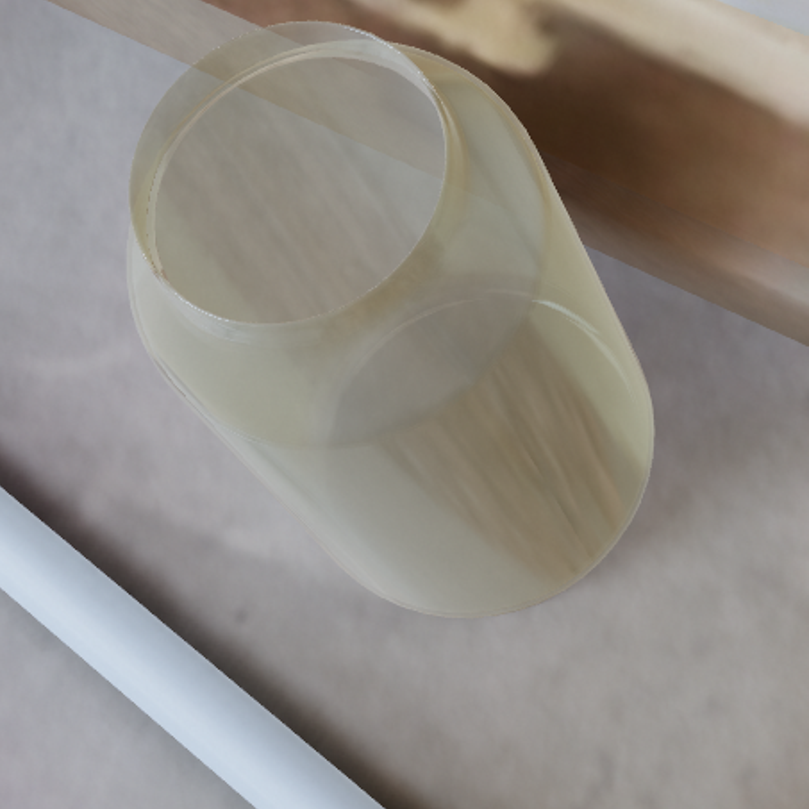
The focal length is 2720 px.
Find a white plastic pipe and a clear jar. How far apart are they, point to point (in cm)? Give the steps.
White plastic pipe: pixel (258, 736), depth ≈ 89.1 cm
Clear jar: pixel (288, 315), depth ≈ 90.3 cm
Gap across the image ≈ 13.9 cm
Depth gap = 90.3 - 89.1 = 1.2 cm
Distance = √(gap across the image² + depth gap²) = √(13.9² + 1.2²) = 14.0 cm
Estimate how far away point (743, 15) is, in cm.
87.0
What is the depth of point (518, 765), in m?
0.889
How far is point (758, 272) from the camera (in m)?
0.865
